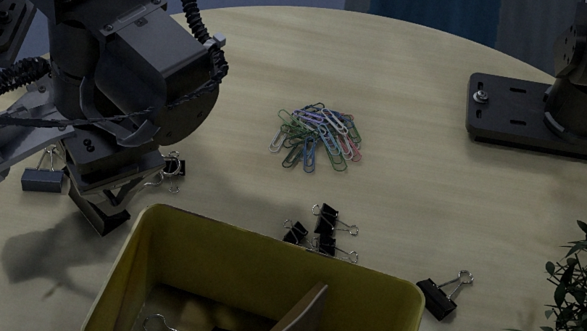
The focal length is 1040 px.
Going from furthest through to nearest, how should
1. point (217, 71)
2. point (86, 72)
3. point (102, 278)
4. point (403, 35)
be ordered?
1. point (403, 35)
2. point (102, 278)
3. point (86, 72)
4. point (217, 71)

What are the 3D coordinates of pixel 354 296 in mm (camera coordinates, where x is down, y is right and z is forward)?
(94, 44, 748)

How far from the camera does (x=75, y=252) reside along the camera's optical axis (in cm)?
82.7

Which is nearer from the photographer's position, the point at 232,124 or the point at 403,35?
the point at 232,124

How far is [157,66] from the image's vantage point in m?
0.620

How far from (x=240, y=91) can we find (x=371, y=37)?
151 millimetres

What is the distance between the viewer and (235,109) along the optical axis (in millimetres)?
937

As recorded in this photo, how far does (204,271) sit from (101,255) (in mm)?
98

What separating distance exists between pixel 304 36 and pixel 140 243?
338 millimetres

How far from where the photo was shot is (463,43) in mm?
1020

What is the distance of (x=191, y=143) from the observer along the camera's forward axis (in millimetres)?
908

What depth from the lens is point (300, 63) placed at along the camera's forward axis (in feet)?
3.222

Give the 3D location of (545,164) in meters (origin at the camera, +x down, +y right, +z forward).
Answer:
(-0.001, 0.226, 0.933)

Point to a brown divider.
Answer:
(304,323)

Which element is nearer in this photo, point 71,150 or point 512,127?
point 71,150

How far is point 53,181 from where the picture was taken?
84.9 centimetres

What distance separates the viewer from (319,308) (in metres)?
0.746

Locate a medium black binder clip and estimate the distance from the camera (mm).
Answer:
[432, 297], 816 mm

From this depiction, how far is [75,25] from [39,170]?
0.236 m
